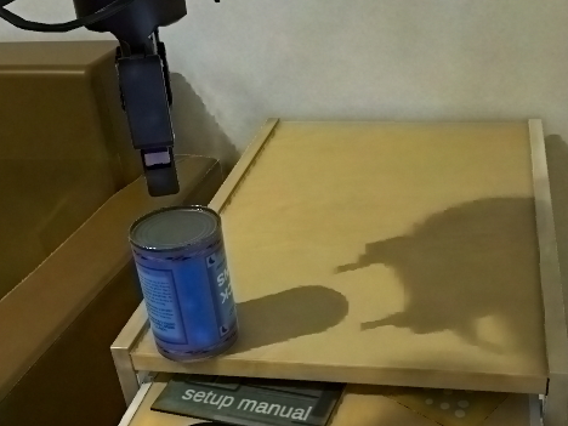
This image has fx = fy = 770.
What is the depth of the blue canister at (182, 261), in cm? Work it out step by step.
True span ≈ 13.4 cm
Edge pixels: (169, 206), (207, 359)
Span in the image = √((207 − 169)² + (359 − 206)²) = 158 px
Distance = focal length × true span / span in the image = 770 × 13.4 / 158 = 65.3 cm
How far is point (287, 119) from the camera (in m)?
1.17
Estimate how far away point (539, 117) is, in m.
1.09
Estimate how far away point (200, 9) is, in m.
1.11
